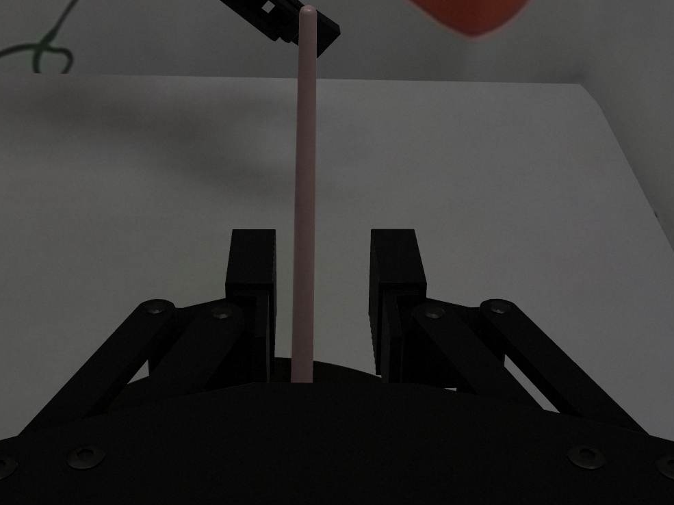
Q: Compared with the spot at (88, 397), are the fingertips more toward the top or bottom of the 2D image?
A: Top
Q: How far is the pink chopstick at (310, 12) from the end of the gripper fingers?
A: 2.1 in
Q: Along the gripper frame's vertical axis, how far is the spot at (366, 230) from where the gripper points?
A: Down 7.0 in
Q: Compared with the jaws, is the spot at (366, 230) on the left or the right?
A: Right
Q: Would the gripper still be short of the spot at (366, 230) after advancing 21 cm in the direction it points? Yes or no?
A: Yes
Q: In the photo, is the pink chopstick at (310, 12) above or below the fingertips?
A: Above
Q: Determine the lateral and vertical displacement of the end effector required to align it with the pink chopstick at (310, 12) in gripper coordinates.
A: Left 0.1 in, up 1.6 in
